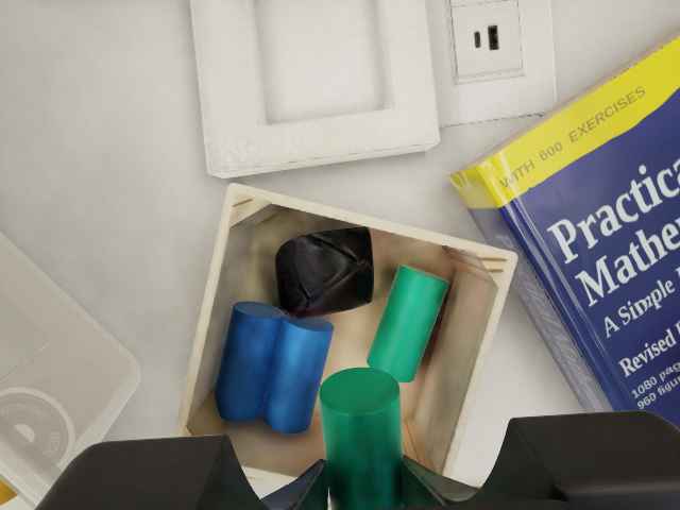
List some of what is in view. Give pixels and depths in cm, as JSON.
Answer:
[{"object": "green cylinder", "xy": [350, 446], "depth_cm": 12.2}, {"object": "blue cylinder", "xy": [281, 409], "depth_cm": 19.9}, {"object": "blue block", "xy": [239, 387], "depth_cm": 19.6}, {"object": "green block", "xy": [423, 289], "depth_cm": 19.2}]

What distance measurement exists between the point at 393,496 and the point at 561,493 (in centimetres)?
11.0

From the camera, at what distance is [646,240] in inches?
7.05

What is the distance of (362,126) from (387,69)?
3.3 centimetres

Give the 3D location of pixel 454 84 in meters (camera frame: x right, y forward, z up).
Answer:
(0.066, 0.212, 0.099)

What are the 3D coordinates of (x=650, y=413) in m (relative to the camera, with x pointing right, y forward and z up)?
(0.039, 0.046, -0.020)

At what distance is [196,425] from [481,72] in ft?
0.797

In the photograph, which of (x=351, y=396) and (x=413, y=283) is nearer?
(x=351, y=396)

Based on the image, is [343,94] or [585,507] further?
[343,94]

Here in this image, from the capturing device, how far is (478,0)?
20.7 centimetres

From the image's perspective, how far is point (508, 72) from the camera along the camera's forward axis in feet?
0.696

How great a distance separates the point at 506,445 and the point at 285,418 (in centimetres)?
17.1

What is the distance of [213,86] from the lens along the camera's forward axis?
7.27 inches

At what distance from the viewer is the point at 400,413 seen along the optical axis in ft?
0.423

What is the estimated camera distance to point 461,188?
20.5 centimetres

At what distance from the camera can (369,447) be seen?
0.398 feet

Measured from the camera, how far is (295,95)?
0.660 feet

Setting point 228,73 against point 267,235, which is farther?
point 267,235
